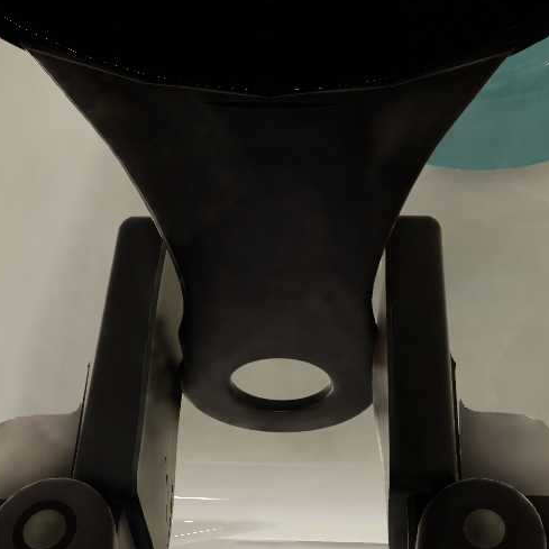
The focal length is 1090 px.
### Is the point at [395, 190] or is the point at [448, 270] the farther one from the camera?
point at [448, 270]

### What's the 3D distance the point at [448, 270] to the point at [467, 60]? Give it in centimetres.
37.1

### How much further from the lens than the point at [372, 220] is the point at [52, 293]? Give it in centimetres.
27.9

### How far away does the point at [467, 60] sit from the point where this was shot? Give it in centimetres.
9.4

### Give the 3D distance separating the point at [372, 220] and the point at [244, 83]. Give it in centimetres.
2.3

